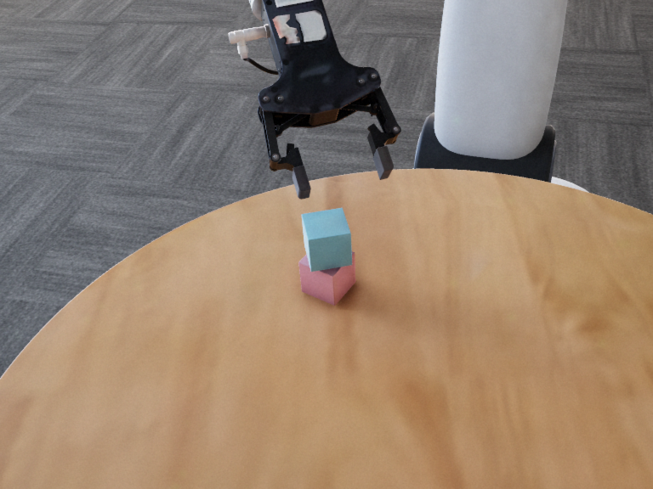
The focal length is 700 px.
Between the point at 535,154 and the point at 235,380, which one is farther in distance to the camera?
the point at 535,154

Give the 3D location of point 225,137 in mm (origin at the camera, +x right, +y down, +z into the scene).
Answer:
(-307, -327, 2145)

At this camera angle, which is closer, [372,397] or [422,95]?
[372,397]

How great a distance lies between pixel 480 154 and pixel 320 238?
51.0 cm

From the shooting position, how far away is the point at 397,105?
2.23m

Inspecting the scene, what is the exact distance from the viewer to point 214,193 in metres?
1.93

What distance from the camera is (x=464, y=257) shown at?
54.8 centimetres

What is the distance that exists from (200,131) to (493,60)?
1.44m

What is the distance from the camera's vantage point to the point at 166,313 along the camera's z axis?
520 millimetres

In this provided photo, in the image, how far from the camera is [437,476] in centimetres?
40.8

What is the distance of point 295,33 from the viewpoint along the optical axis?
51.0cm

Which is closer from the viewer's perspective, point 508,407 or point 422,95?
point 508,407

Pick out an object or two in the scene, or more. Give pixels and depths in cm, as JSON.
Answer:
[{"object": "pink building block", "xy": [312, 283], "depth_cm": 51.5}]

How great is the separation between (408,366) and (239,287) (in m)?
0.15

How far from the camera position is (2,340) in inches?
61.37

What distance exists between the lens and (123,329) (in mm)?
510

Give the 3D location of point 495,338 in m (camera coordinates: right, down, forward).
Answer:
(0.116, 0.065, 0.484)

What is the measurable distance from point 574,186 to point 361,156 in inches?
29.04
